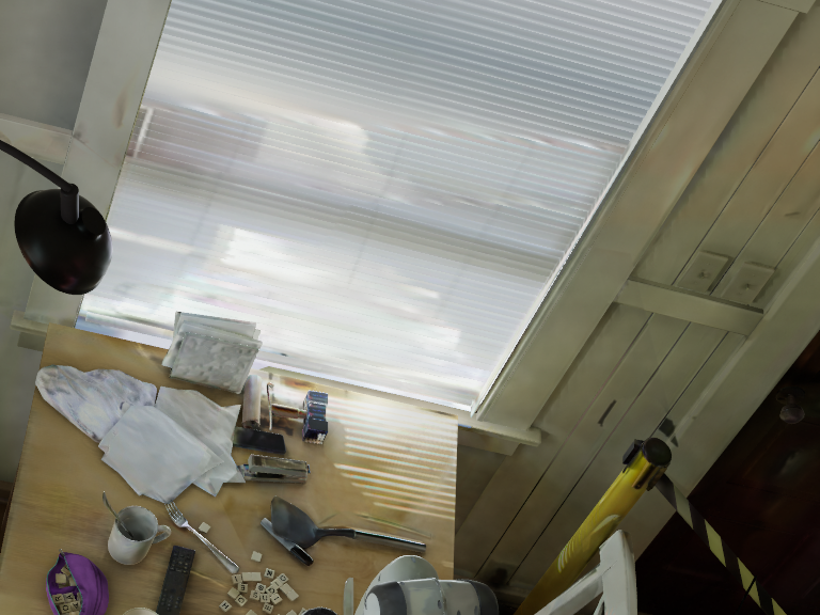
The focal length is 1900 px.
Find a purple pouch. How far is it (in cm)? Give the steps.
Location: (84, 576)
Endpoints: (46, 581), (107, 581)
Size in the image = 107 - 46 = 61 px
True size ≈ 11.7 cm
Distance = focal length * true size / size in the image = 1900 * 11.7 / 61 = 364.4 cm
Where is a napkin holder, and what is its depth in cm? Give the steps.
Location: (232, 351)
Endpoints: (171, 341), (254, 359)
Size in the image = sqrt((254 - 171)^2 + (359 - 341)^2) = 85 px
True size ≈ 17.4 cm
Distance = focal length * true size / size in the image = 1900 * 17.4 / 85 = 388.9 cm
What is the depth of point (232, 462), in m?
3.902
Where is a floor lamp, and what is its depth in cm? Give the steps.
Location: (74, 242)
Endpoints: (17, 241), (77, 187)
Size in the image = sqrt((77 - 17)^2 + (241 - 187)^2) = 81 px
True size ≈ 15.2 cm
Distance = focal length * true size / size in the image = 1900 * 15.2 / 81 = 356.5 cm
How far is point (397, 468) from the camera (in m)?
4.043
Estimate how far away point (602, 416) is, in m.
4.239
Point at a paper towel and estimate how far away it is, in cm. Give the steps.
Location: (173, 459)
Endpoints: (117, 422), (188, 484)
Size in the image = sqrt((188 - 117)^2 + (484 - 422)^2) = 94 px
True size ≈ 19.2 cm
Distance = focal length * true size / size in the image = 1900 * 19.2 / 94 = 388.1 cm
